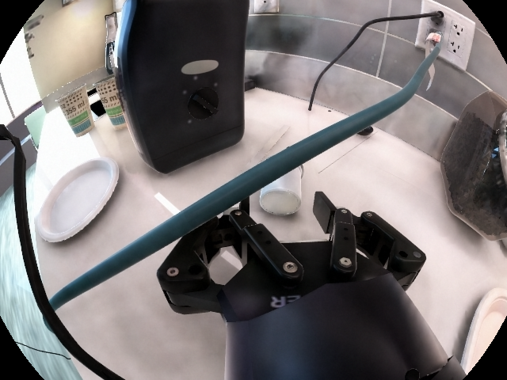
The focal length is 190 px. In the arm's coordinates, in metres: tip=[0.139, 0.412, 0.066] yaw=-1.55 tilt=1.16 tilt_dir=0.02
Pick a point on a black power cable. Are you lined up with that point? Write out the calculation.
Black power cable: pixel (381, 20)
Spot straight below the gripper: (278, 214)
Error right in the picture ≈ 0.172 m
Error up in the picture ≈ 0.188 m
Picture right, in the arm's axes = (cos(yaw), sin(yaw)) = (cos(-1.55), sin(-1.55)) = (0.021, -1.000)
Picture up, in the arm's axes = (-sin(yaw), cos(yaw)) = (1.000, 0.021)
Move = error right × picture right + error up × picture up = 0.172 × (0.021, -1.000) + 0.188 × (1.000, 0.021) = (0.192, -0.168) m
New position = tip + move = (0.139, 0.412) + (0.192, -0.168) = (0.331, 0.244) m
Length of the move = √(0.192² + (-0.168)²) = 0.255 m
Lined up (within 0.02 m)? 0.255 ≥ 0.02, so no
